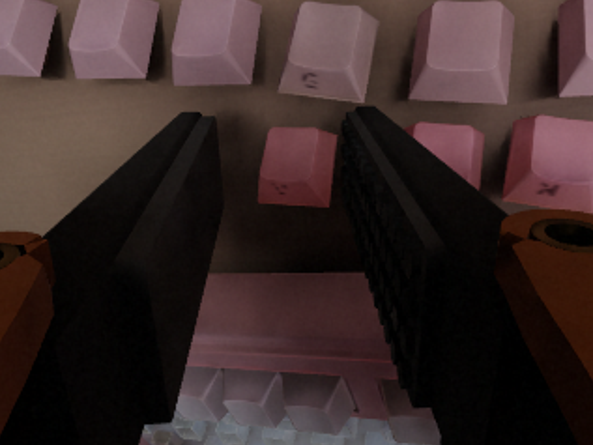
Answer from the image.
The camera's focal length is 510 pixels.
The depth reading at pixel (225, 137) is 0.14 meters.
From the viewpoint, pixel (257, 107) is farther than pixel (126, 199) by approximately 0.07 meters.
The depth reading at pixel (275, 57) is 0.12 meters.
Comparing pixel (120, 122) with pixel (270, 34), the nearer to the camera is pixel (270, 34).
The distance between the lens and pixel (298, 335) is 0.14 meters.
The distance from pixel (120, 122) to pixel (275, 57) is 0.05 meters.
